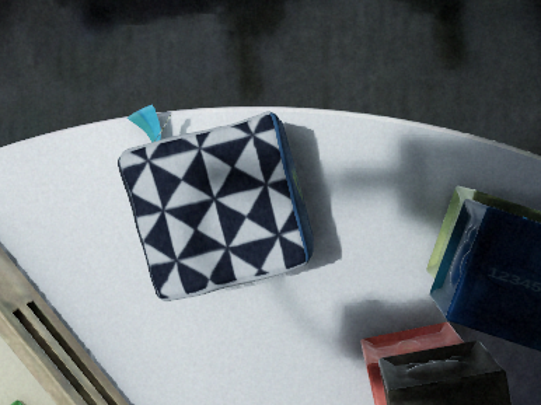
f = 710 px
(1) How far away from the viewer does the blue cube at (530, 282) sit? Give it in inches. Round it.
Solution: Around 12 in.
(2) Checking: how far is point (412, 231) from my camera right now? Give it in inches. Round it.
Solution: Looks like 16 in.
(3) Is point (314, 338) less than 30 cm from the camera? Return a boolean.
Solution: False
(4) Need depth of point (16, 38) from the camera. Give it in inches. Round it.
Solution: Looks like 46 in.
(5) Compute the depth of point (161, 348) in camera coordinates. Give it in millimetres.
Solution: I'd say 434 mm.
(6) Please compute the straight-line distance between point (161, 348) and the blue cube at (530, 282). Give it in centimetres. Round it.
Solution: ~22 cm
